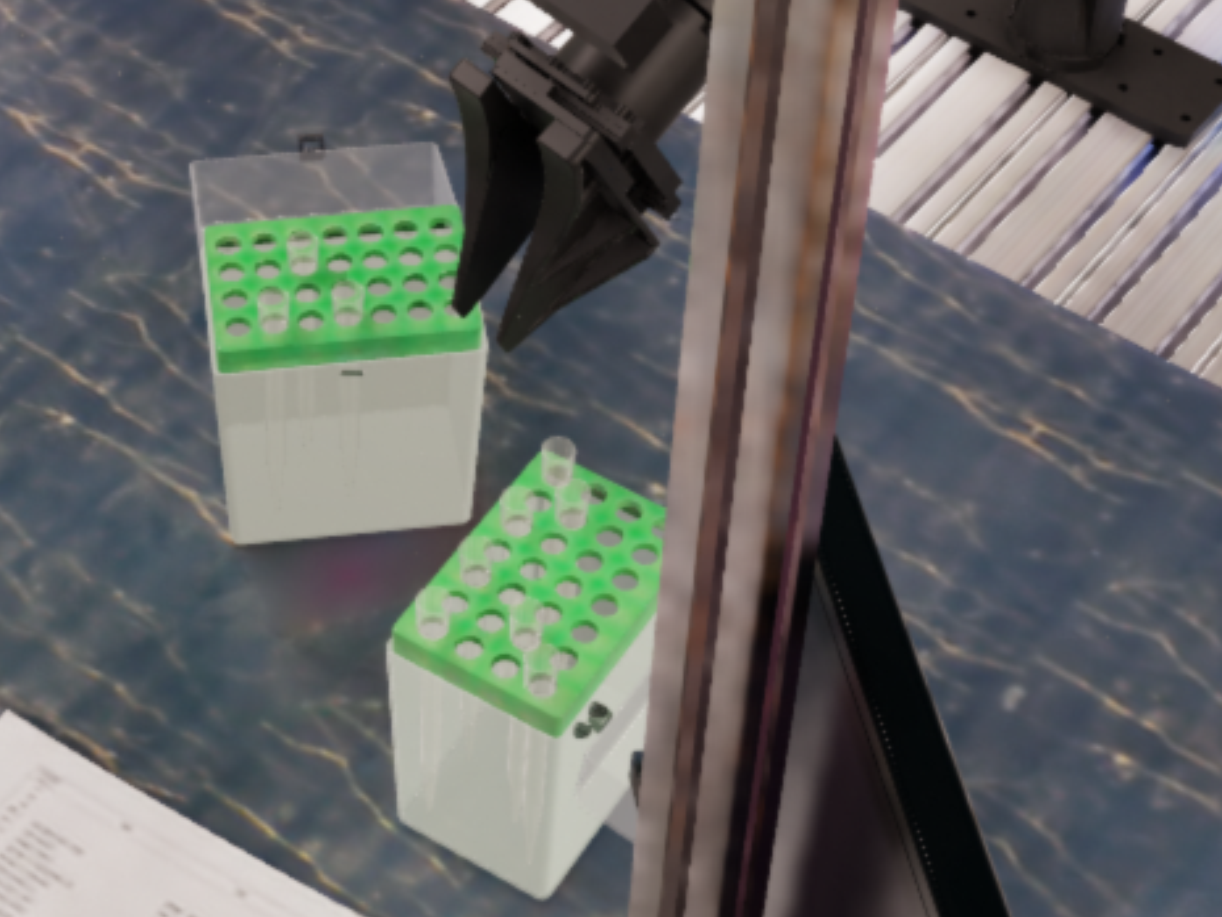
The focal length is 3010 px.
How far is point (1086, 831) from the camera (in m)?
1.339
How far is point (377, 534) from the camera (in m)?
1.456
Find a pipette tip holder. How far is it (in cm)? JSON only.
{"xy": [411, 440], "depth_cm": 141.1}
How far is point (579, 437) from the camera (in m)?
1.506
